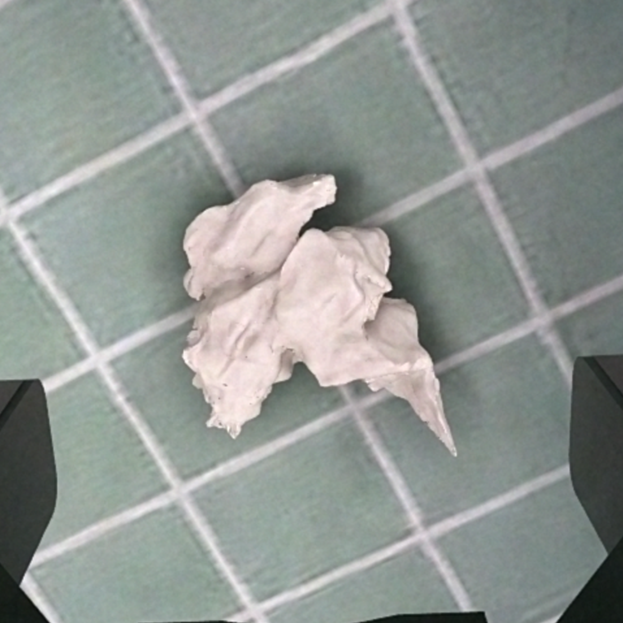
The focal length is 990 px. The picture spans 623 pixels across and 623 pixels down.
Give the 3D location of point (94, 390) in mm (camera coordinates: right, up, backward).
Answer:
(-51, -19, -231)

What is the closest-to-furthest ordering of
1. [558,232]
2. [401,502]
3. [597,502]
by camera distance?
[597,502] < [558,232] < [401,502]

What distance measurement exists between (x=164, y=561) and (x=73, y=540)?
0.023m

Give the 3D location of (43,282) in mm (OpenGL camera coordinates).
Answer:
(-61, 6, -222)

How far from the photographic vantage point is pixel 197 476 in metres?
0.238

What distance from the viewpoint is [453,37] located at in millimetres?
206

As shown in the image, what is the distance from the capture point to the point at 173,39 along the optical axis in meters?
0.206

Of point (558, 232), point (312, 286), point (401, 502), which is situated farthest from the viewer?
point (401, 502)

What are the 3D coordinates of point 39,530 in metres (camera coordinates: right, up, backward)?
(-0.039, -0.032, -0.142)

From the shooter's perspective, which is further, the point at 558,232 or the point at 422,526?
the point at 422,526

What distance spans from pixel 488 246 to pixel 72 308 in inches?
3.73

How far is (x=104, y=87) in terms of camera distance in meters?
0.209

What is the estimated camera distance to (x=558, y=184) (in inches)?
8.49

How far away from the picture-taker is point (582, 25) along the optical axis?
0.206 m

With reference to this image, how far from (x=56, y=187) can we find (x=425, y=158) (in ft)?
0.264

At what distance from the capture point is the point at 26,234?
0.219 m

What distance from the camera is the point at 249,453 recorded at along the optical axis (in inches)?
9.31

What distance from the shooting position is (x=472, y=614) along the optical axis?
88 mm

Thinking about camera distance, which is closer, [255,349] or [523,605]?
[255,349]

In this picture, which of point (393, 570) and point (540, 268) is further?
point (393, 570)

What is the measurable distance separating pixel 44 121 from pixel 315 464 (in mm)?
100

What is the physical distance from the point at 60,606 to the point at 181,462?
0.171 feet

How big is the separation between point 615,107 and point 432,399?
0.240 ft
